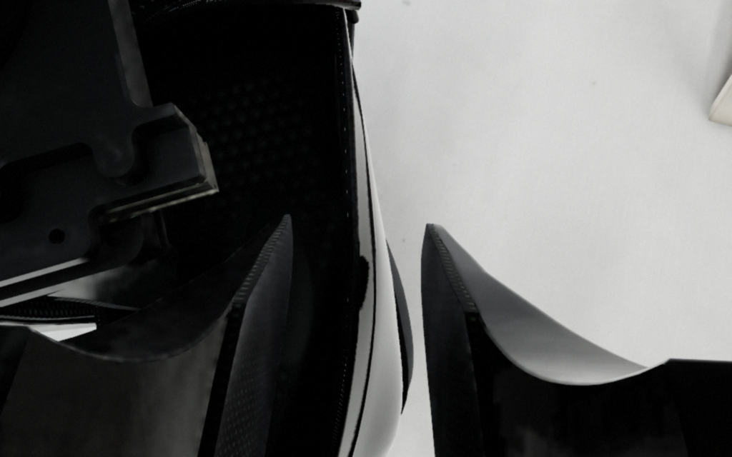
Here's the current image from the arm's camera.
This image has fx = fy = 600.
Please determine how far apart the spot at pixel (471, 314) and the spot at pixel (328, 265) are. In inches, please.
4.3 inches

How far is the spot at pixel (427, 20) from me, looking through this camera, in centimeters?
39.8 centimeters

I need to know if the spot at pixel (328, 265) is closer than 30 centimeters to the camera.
yes

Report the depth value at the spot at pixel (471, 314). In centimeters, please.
9.2 centimeters

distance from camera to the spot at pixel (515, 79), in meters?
0.369 meters

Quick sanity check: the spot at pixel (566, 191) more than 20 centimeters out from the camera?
yes

